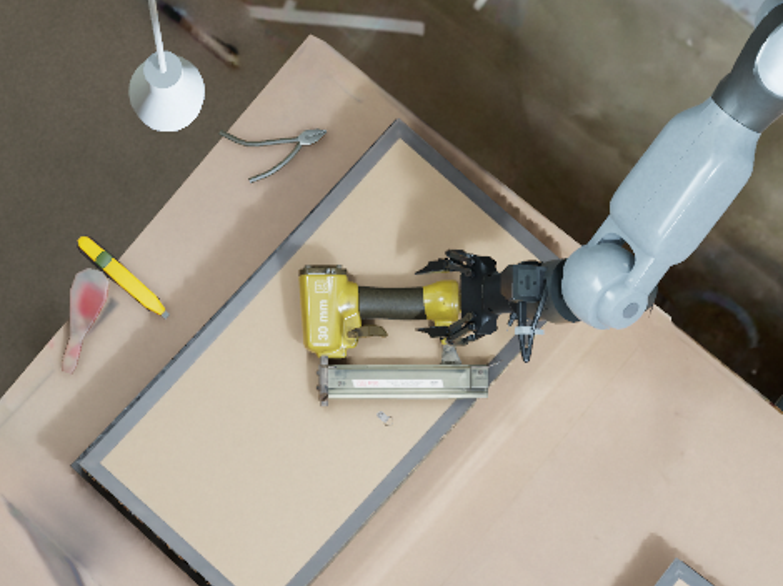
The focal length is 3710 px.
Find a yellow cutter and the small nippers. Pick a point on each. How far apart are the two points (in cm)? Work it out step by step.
Yellow cutter: pixel (122, 278), depth ≈ 460.1 cm
Small nippers: pixel (307, 135), depth ≈ 462.2 cm
Offset in the image plane ≈ 29.2 cm
Depth offset = 462.2 - 460.1 = 2.1 cm
Straight-line distance = sqrt(offset in the image plane^2 + depth offset^2) = sqrt(29.2^2 + 2.1^2) = 29.3 cm
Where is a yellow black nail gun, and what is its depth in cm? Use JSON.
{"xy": [339, 302], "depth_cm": 445.4}
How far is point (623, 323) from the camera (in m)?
4.194
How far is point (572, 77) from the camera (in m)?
5.572
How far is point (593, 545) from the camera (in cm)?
453.6
